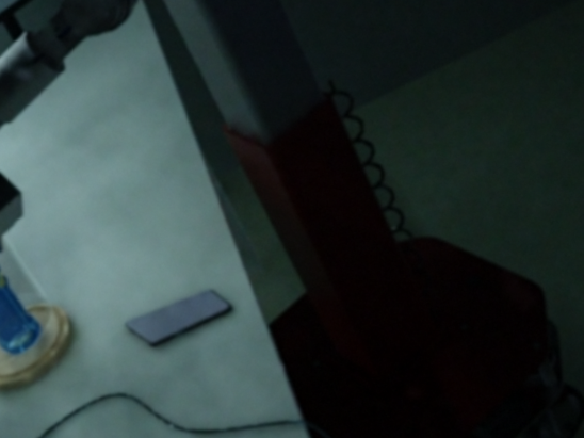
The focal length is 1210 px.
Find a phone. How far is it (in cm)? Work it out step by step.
Location: (148, 324)
Edges: (136, 335), (226, 301)
Apparent size = sqrt((226 - 136)^2 + (335 - 301)^2) = 96 px
Actual size: about 14.2 cm
Distance = focal length * actual size / apparent size = 1210 * 14.2 / 96 = 179.0 cm
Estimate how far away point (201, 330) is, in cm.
171.0
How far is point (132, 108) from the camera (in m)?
2.293
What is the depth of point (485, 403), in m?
1.965
